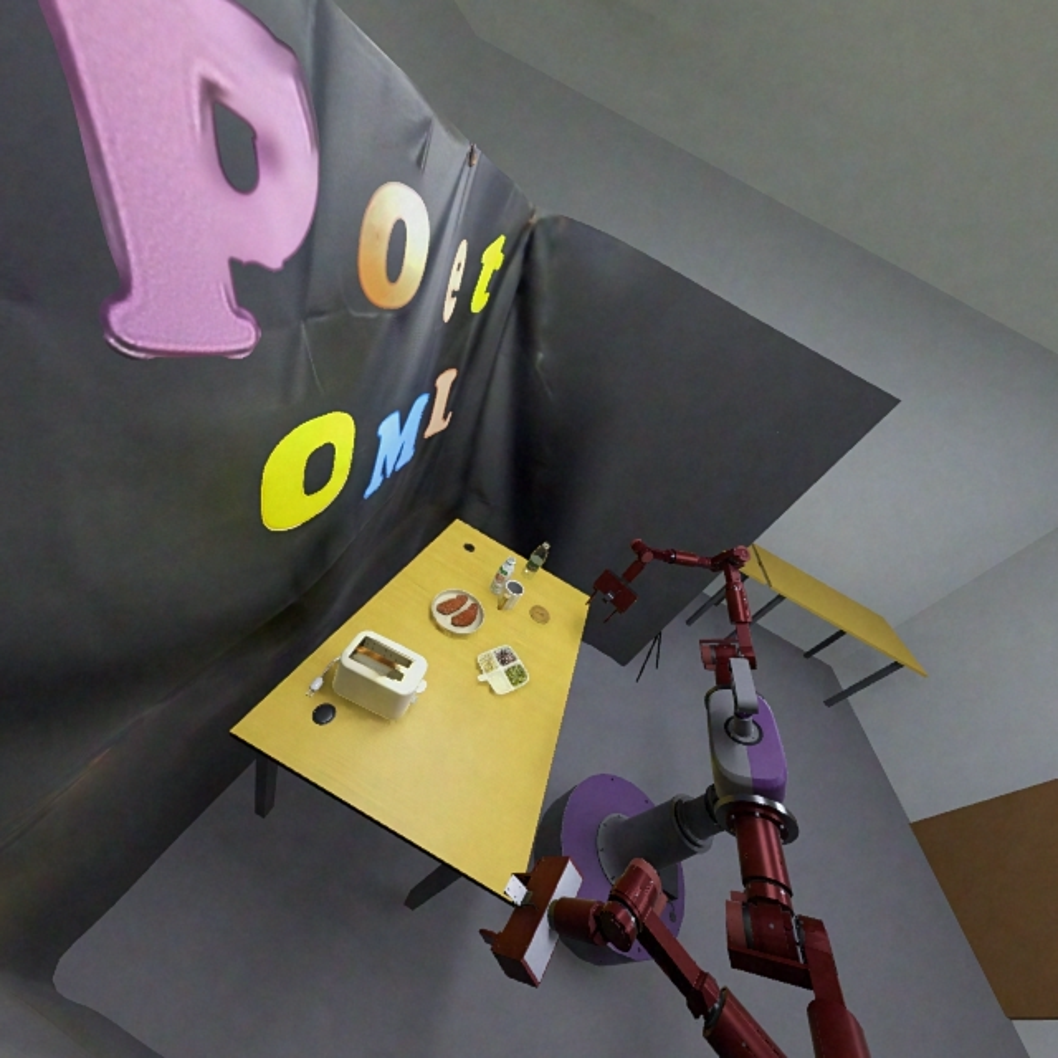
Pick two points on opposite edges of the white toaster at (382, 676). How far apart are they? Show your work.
Actual span ≈ 22.2 cm
Edge pixels: (340, 655), (414, 692)
Span in pixels = √((414 − 340)² + (692 − 655)²) = 83 px
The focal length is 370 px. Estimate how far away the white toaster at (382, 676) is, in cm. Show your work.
Distance from the camera = focal length × actual span ÷ span in pixels = 370 × 22.2 ÷ 83 = 99.0 cm
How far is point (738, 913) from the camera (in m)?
0.745
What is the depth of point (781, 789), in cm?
87.3
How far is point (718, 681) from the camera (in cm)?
123.9
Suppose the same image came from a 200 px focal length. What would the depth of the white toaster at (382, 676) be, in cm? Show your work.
Distance from the camera = focal length × actual span ÷ span in pixels = 200 × 22.2 ÷ 83 = 53.5 cm
